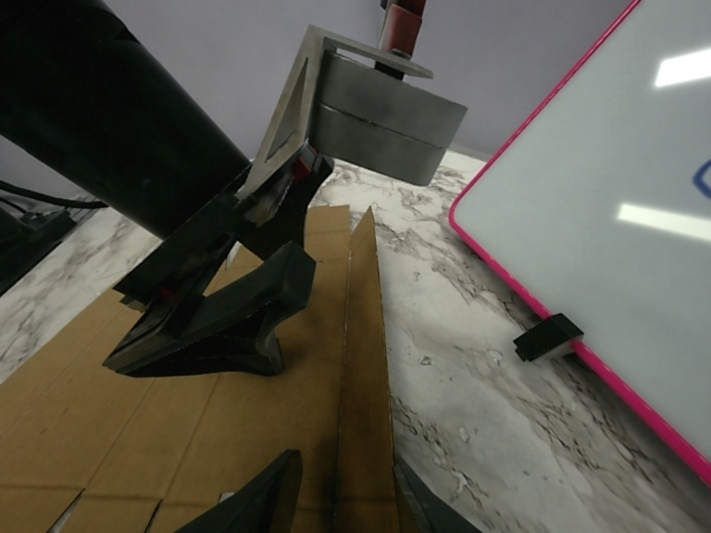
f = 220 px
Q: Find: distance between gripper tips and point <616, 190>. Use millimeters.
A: 202 mm
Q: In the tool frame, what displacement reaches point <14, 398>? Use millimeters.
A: 254 mm to the left, then 41 mm down, then 63 mm forward
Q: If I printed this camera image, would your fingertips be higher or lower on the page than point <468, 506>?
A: higher
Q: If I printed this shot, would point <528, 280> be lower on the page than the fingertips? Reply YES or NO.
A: NO
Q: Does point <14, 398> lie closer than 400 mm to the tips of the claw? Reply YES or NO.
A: YES
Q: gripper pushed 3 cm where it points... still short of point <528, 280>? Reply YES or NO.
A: YES
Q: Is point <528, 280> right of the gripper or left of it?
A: right
